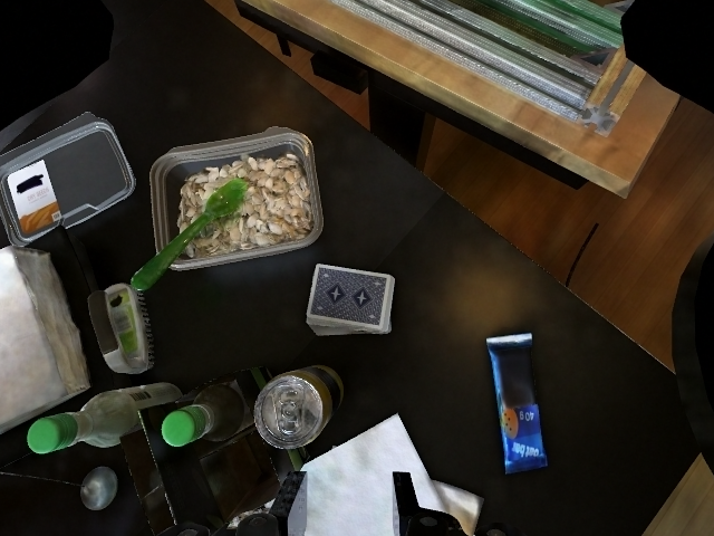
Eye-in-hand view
**Question:** What's the depth of the blue snack packet at (x=515, y=419) in this frame? Answer in a sentence.
**Answer:** From the viewpoint of this photo, the blue snack packet at (x=515, y=419) is 16.1 in away.

**Question:** In this picture, how far from the camera is the clear plastic container at (x=58, y=171)? Answer in a sentence.
**Answer:** The clear plastic container at (x=58, y=171) is at a depth of 20.3 in.

**Question:** quick q: point (x=157, y=436) under 5 in from the cam?
**Answer:** no

**Question:** Report the point-to-point distance between the blue snack packet at (x=515, y=419) and the clear plastic container at (x=58, y=171). Answer in a sentence.
**Answer:** In the real scene, the blue snack packet at (x=515, y=419) and the clear plastic container at (x=58, y=171) are separated by 24.8 in, point to point.

**Question:** Which is nearer to the camera, would you say: point (x=619, y=59) or point (x=626, y=275)? Answer in a sentence.
**Answer:** Comparing point (x=619, y=59) and point (x=626, y=275), the smaller distance from the camera belongs to point (x=619, y=59).

**Question:** Straight-line distance, point (x=712, y=121) to point (x=576, y=192)? Answer in a sentence.
**Answer:** The real-world distance between point (x=712, y=121) and point (x=576, y=192) is approximately 20.3 in.

